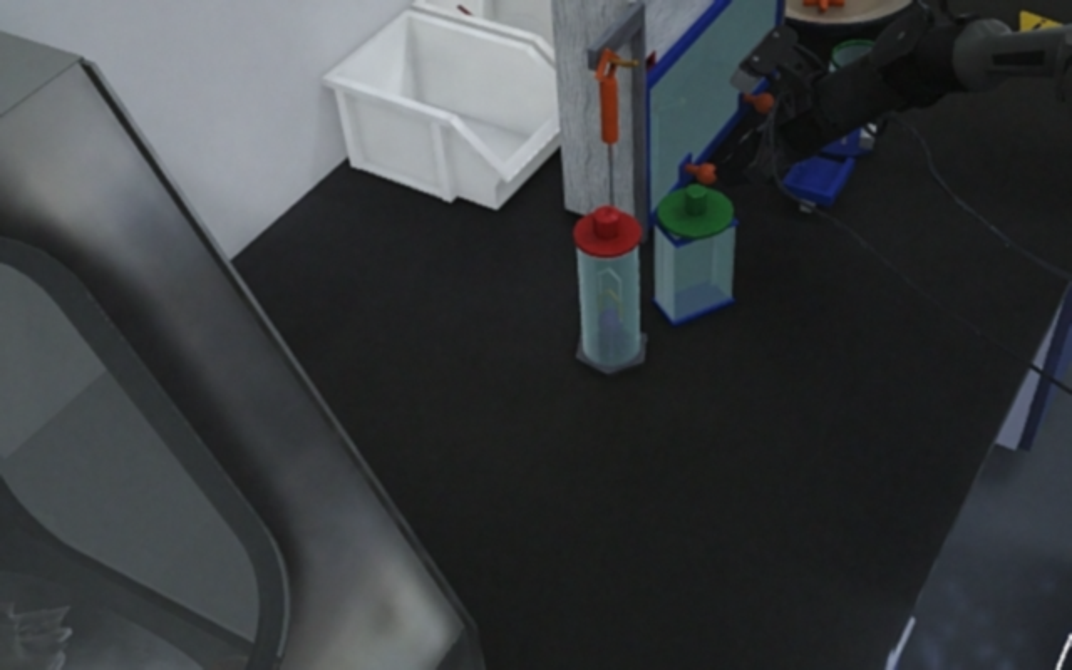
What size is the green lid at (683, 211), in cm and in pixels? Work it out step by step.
Real size ≈ 6.8 cm
Opposite edges: (656, 211), (733, 211)
Apparent size = 733 − 656 = 77 px
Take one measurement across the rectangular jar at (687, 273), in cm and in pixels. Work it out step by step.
Real size ≈ 7.3 cm
Opposite edges: (655, 273), (733, 273)
Apparent size = 733 − 655 = 78 px
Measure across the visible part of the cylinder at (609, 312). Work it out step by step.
Real size ≈ 5.1 cm
Opposite edges: (581, 312), (639, 312)
Apparent size = 639 − 581 = 58 px
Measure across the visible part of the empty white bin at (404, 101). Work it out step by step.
Real size ≈ 18.6 cm
Opposite edges: (418, 189), (466, 26)
Apparent size = √((466 − 418)² + (189 − 26)²) = 170 px
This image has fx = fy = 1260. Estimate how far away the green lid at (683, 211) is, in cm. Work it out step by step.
Depth = focal length × real size ÷ apparent size = 1260 × 6.8 ÷ 77 = 111.3 cm
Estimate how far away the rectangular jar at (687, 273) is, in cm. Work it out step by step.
Depth = focal length × real size ÷ apparent size = 1260 × 7.3 ÷ 78 = 117.9 cm
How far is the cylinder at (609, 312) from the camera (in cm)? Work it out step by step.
Depth = focal length × real size ÷ apparent size = 1260 × 5.1 ÷ 58 = 110.8 cm
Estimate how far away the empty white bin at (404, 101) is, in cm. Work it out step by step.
Depth = focal length × real size ÷ apparent size = 1260 × 18.6 ÷ 170 = 137.9 cm
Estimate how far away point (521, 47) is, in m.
1.34
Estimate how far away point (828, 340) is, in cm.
116.0
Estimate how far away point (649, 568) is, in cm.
99.9
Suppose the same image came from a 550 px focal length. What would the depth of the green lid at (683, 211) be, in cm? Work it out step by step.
Depth = focal length × real size ÷ apparent size = 550 × 6.8 ÷ 77 = 48.6 cm
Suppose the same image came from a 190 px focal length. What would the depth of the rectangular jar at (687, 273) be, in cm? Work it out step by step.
Depth = focal length × real size ÷ apparent size = 190 × 7.3 ÷ 78 = 17.8 cm
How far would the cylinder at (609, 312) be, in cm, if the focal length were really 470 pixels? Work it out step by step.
Depth = focal length × real size ÷ apparent size = 470 × 5.1 ÷ 58 = 41.3 cm
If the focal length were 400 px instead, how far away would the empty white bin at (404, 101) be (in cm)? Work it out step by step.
Depth = focal length × real size ÷ apparent size = 400 × 18.6 ÷ 170 = 43.8 cm
